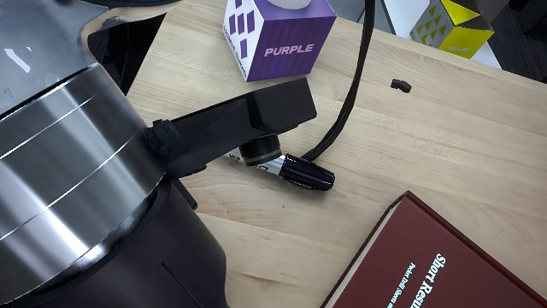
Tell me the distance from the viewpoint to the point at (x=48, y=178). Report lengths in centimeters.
The range from the camera to the point at (x=48, y=178) is 11.6 cm.
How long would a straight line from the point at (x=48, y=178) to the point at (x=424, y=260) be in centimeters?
The actual distance between the point at (x=48, y=178) and the point at (x=424, y=260) is close to 28.1 cm.
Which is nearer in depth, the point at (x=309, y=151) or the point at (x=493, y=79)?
Between the point at (x=493, y=79) and the point at (x=309, y=151), the nearer to the camera turns out to be the point at (x=309, y=151).
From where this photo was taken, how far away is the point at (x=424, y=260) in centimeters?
The distance from the camera to the point at (x=424, y=260) is 31.1 cm.
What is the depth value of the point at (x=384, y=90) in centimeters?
The distance from the camera to the point at (x=384, y=90) is 46.8 cm.
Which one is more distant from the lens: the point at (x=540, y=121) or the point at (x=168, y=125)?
Of the point at (x=540, y=121) and the point at (x=168, y=125), the one with the larger depth is the point at (x=540, y=121).
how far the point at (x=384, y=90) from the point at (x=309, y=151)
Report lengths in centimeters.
As the crow flies, the point at (x=384, y=90) to the point at (x=309, y=151) is 15.1 cm.
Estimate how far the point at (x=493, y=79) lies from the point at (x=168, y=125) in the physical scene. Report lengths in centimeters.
The Euclidean distance from the point at (x=168, y=125) to the point at (x=493, y=79) measures 52.6 cm.
